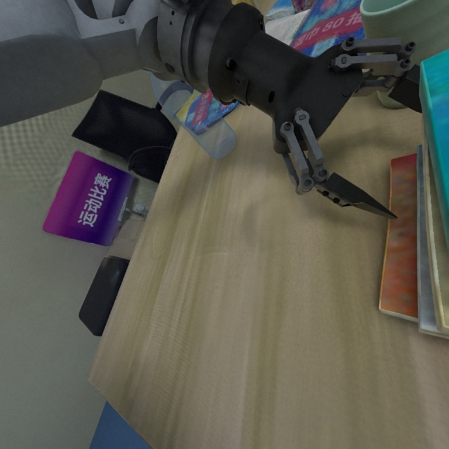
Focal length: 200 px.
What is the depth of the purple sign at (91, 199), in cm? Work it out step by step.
Actual span ≈ 61.2 cm
Endpoints: (74, 239), (107, 163)
Apparent span = √((107 − 74)² + (239 − 163)²) = 83 px
Distance from the camera = focal length × actual span ÷ apparent span = 200 × 61.2 ÷ 83 = 147.5 cm
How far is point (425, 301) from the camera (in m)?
0.12
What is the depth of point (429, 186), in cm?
10.4
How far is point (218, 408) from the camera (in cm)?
21.9
